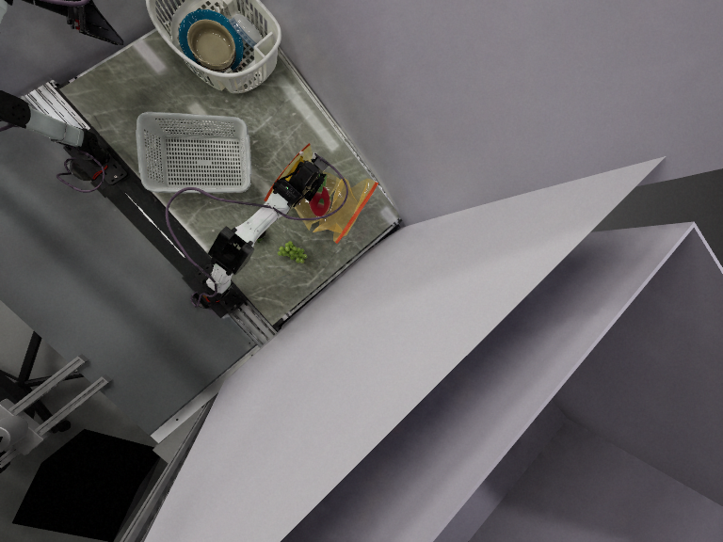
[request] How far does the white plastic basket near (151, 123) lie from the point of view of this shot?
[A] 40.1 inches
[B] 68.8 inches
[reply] A
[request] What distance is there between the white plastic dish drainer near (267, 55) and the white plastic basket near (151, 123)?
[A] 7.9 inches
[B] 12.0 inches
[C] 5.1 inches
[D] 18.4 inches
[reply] D
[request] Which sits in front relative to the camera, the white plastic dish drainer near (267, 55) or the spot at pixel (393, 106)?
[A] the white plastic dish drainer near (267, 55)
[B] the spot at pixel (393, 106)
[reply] B
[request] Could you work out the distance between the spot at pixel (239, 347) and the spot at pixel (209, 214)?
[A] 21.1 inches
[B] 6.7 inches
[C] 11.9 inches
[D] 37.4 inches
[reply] A
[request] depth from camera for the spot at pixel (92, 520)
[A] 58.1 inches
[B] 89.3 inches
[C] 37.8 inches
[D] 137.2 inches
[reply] A
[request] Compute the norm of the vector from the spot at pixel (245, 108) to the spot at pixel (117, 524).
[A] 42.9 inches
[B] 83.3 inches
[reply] B
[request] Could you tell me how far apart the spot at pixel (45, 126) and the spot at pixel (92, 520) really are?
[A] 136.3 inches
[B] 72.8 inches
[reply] B
